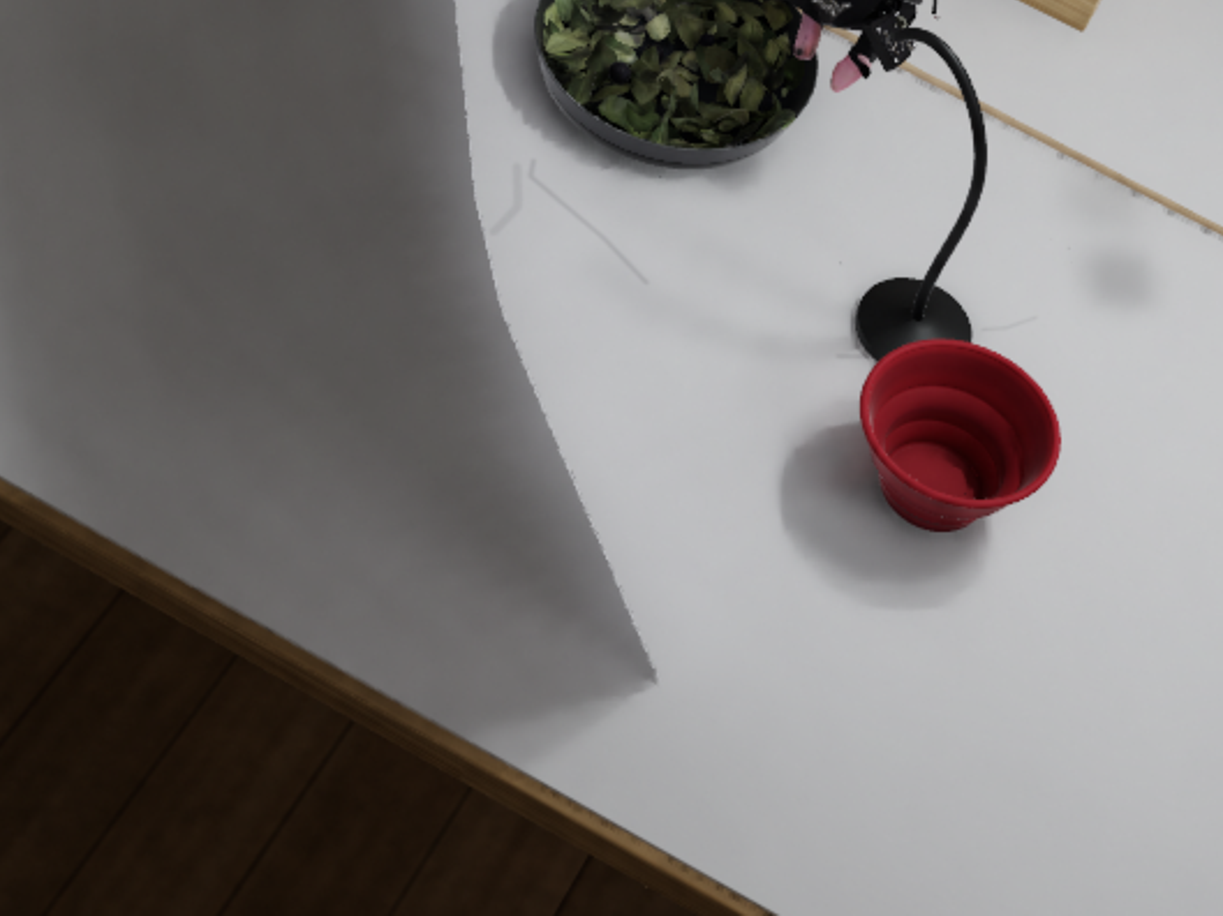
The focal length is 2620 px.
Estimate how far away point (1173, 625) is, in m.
1.741
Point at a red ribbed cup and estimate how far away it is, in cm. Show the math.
Location: (976, 412)
Endpoints: (931, 340), (990, 515)
Size in the image = √((990 − 931)² + (515 − 340)²) = 185 px
Physical size ≈ 12.7 cm
Distance from the camera = focal length × physical size / size in the image = 2620 × 12.7 / 185 = 179.9 cm
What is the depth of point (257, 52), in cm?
191.3
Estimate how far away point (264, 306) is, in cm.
176.4
